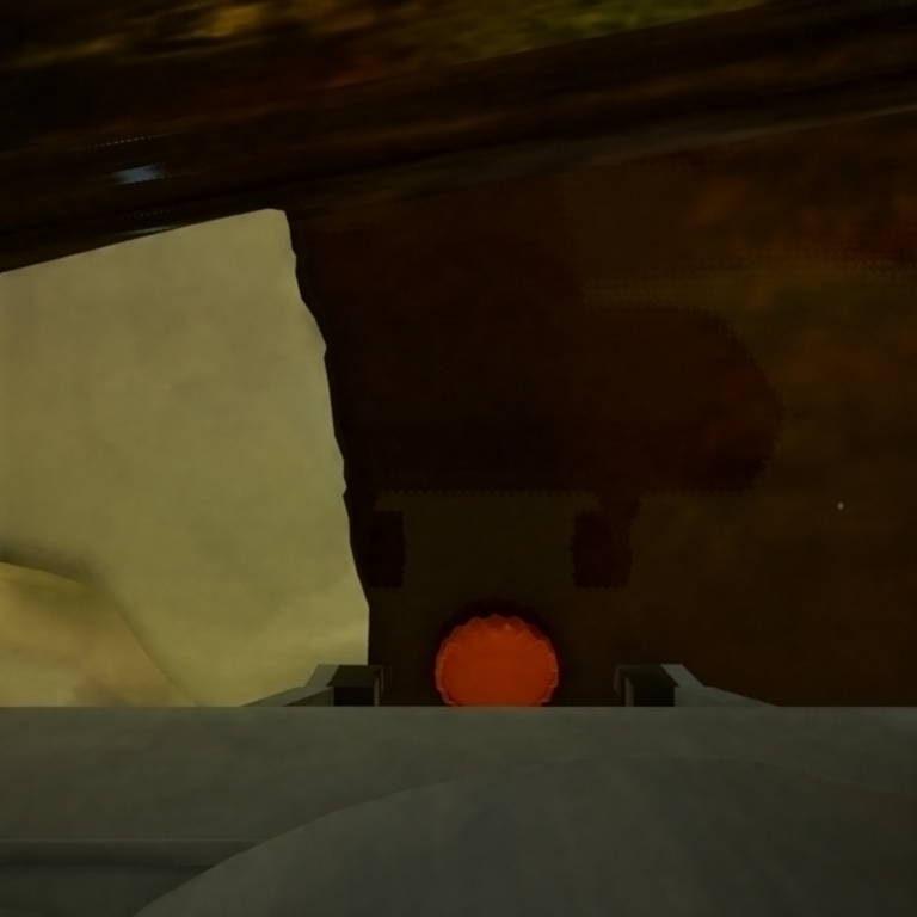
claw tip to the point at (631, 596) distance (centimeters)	4.3
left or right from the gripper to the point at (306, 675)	left
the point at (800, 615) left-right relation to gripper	right
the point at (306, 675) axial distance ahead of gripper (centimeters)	2.5
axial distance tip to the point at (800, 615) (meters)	0.019
